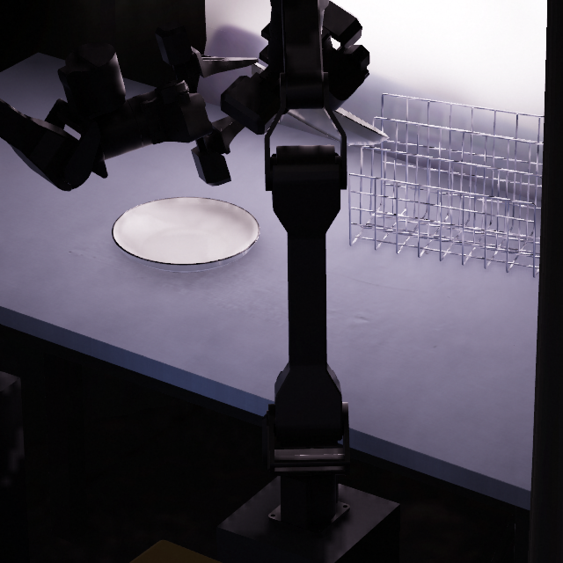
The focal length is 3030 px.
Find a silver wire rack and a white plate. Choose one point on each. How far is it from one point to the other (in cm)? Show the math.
Silver wire rack: pixel (497, 246), depth ≈ 370.3 cm
White plate: pixel (185, 229), depth ≈ 374.0 cm
Difference in the image plane ≈ 38.6 cm
Depth difference = 374.0 - 370.3 = 3.7 cm
Straight-line distance = √(difference in the image plane² + depth difference²) = √(38.6² + 3.7²) = 38.8 cm
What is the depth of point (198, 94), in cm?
336.4
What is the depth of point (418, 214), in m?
3.667
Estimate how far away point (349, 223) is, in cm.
370.3
